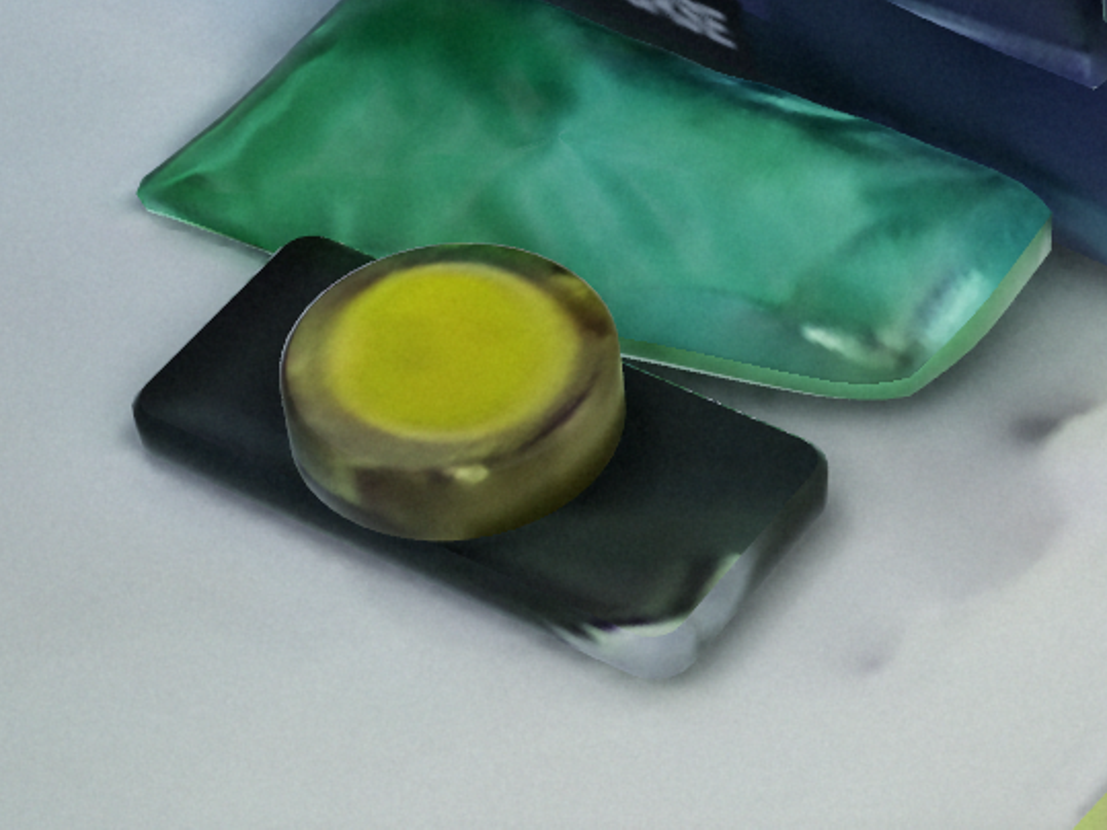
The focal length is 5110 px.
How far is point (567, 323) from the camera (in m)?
1.063
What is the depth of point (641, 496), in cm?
105.4
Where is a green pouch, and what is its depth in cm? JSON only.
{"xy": [873, 305], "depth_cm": 108.4}
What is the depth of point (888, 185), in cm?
109.9
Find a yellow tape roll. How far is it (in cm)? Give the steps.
Location: (442, 389)
Endpoints: (285, 419), (622, 363)
Apparent size = sqrt((622 - 285)**2 + (419 - 363)**2) = 342 px
Actual size ~ 7.0 cm
Distance from the camera = focal length * actual size / apparent size = 5110 * 7.0 / 342 = 104.6 cm
